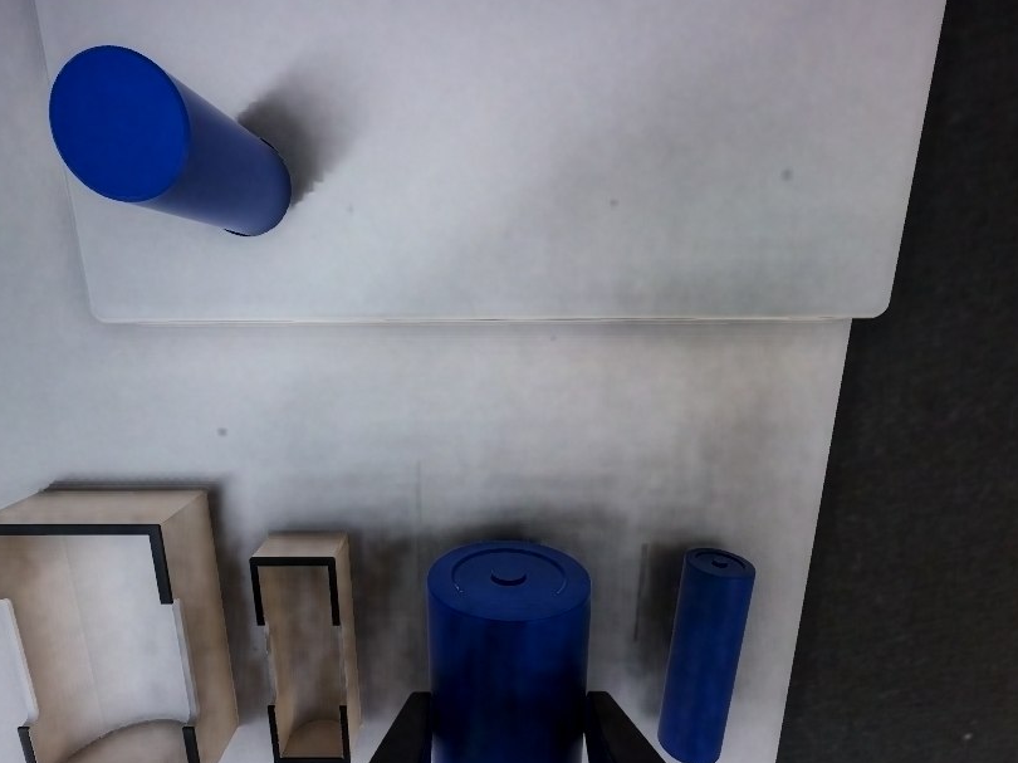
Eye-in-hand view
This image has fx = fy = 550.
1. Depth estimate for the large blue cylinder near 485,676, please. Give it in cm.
roughly 10.0cm
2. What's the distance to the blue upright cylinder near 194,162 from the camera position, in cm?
roughly 6.6cm
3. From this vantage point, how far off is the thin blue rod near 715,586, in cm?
roughly 11.8cm
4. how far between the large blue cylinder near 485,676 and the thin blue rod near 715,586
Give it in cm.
roughly 5.4cm
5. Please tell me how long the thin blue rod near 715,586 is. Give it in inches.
roughly 2.0in
